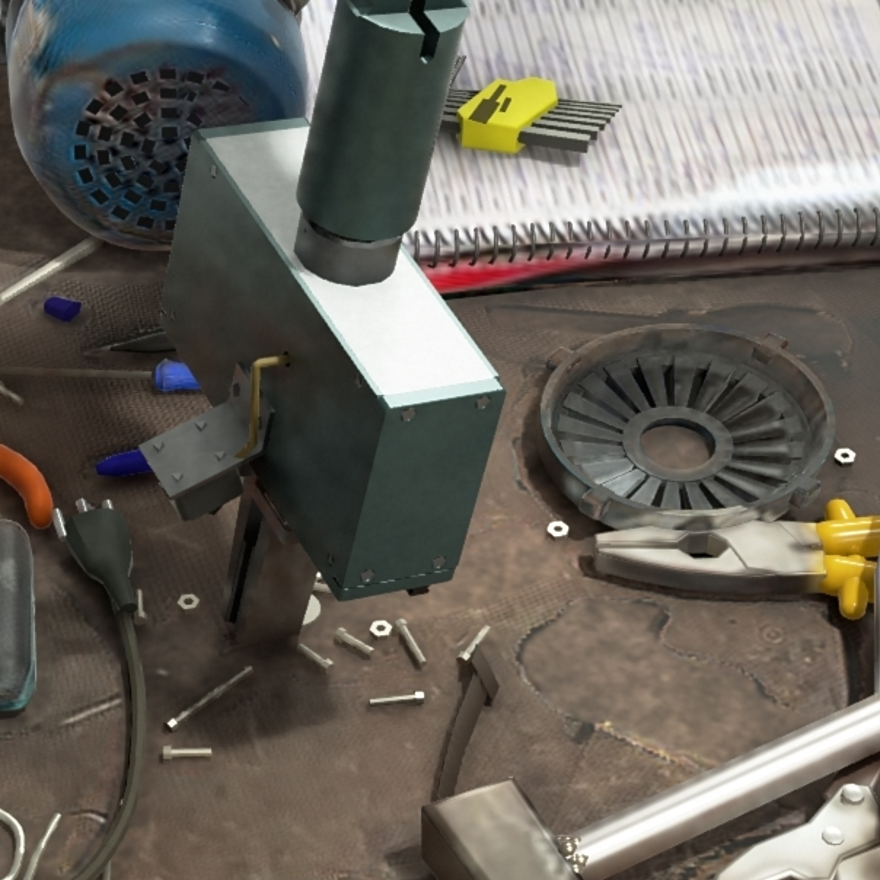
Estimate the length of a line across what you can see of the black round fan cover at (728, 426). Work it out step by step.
Real size ≈ 11.2 cm
Edge pixels: (536, 426), (834, 426)
Apparent size = 834 − 536 = 298 px
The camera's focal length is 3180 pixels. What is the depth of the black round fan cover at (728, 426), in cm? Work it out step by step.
Distance = focal length × real size ÷ apparent size = 3180 × 11.2 ÷ 298 = 119.5 cm
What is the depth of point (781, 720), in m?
1.122
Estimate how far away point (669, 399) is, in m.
1.236
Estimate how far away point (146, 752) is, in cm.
110.6
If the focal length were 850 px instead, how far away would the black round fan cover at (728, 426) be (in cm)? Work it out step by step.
Distance = focal length × real size ÷ apparent size = 850 × 11.2 ÷ 298 = 31.9 cm
